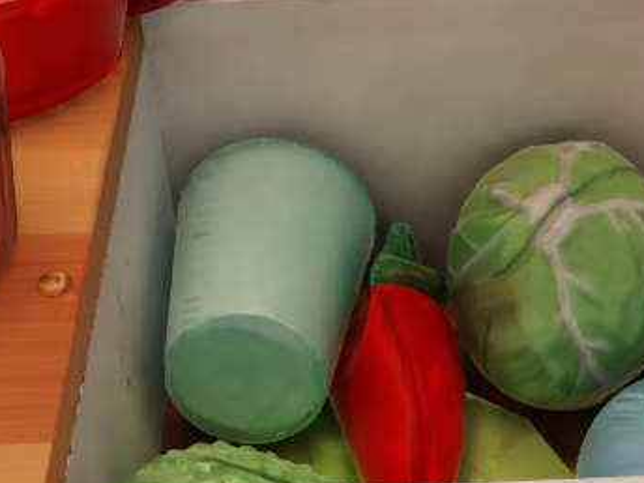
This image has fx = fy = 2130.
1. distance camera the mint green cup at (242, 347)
~0.480 m
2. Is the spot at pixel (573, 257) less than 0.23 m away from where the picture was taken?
no
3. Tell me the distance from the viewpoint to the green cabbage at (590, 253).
~0.487 m
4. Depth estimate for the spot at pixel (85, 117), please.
~0.471 m
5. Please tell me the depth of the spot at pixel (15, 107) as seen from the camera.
~0.468 m
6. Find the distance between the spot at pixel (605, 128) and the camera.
~0.522 m
